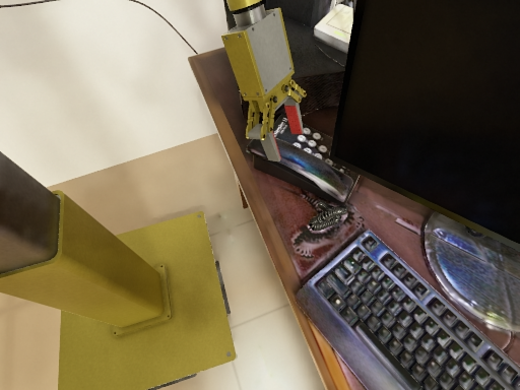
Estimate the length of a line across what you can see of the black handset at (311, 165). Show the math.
Actual size ≈ 4.3 cm
Edges: (305, 176), (317, 157)
Size in pixels = √((317 − 305)² + (176 − 157)²) = 22 px
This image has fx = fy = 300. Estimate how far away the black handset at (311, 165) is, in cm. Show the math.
Depth = focal length × actual size ÷ size in pixels = 300 × 4.3 ÷ 22 = 58.6 cm
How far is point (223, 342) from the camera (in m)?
0.89
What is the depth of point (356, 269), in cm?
48.4
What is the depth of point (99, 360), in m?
0.88
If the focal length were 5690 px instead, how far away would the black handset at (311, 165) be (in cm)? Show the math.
Depth = focal length × actual size ÷ size in pixels = 5690 × 4.3 ÷ 22 = 1112.1 cm
